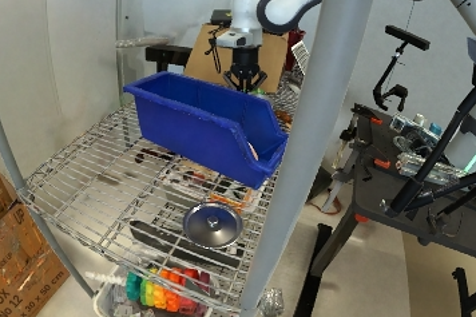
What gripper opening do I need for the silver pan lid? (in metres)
0.100 m
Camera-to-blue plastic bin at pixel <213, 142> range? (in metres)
0.465 m
